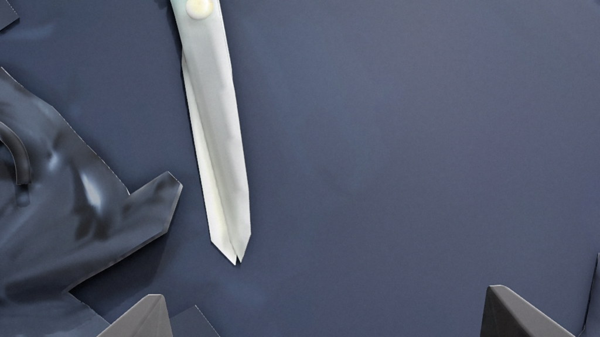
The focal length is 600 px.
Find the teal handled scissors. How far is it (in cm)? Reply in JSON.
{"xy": [197, 21], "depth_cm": 26.2}
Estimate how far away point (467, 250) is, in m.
0.25
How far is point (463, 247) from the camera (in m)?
0.25
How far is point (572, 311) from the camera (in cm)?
24.1
